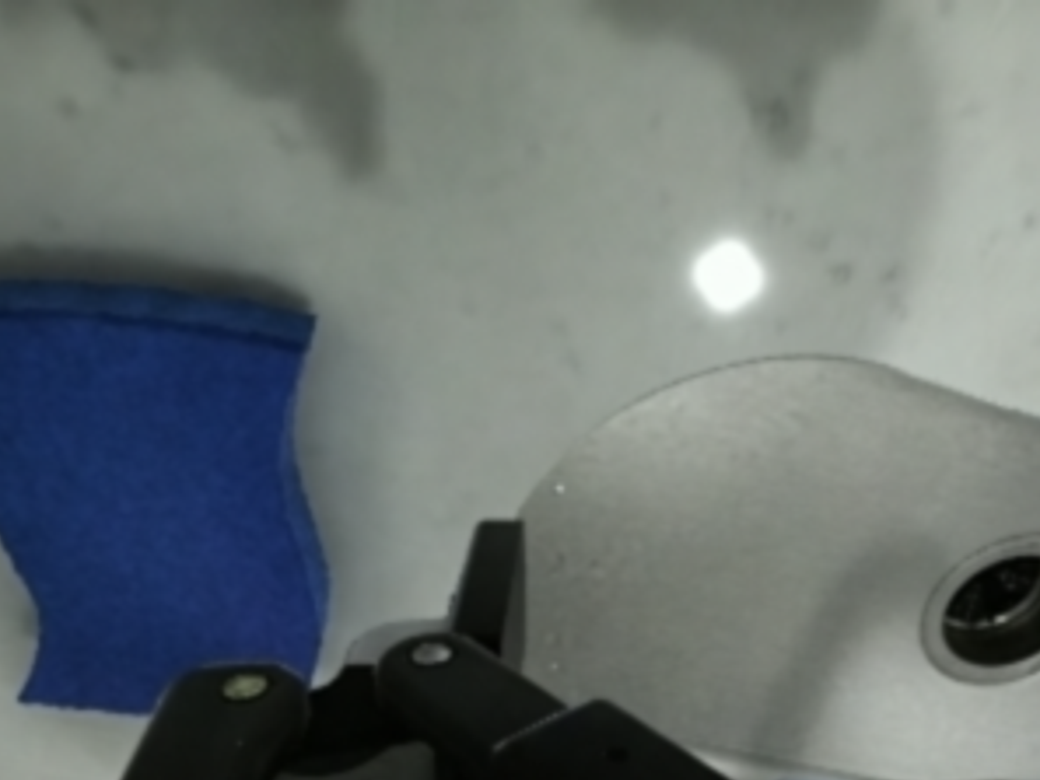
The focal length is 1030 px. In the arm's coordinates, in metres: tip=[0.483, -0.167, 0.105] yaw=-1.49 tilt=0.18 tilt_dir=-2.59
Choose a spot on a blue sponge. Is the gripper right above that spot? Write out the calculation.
Blue sponge: at (110, 390)
Going straight down, the gripper lands at: (693, 314)
Gap right in the image ≈ -0.132 m
Gap up in the image ≈ -0.007 m
Image right, in the arm's axes = (cos(yaw), sin(yaw)) = (cos(-1.49), sin(-1.49)) = (0.081, -0.997)
Image up, in the arm's axes = (-sin(yaw), cos(yaw)) = (0.997, 0.081)
Move = gap right × image right + gap up × image up = -0.132 × (0.081, -0.997) + (-0.007) × (0.997, 0.081) = (-0.018, 0.131) m
Goal = tip + move = (0.483, -0.167) + (-0.018, 0.131) = (0.465, -0.036) m
Length of the move = √((-0.018)² + 0.131²) = 0.132 m
Lined up (within 0.02 m)? 0.132 ≥ 0.02, so no
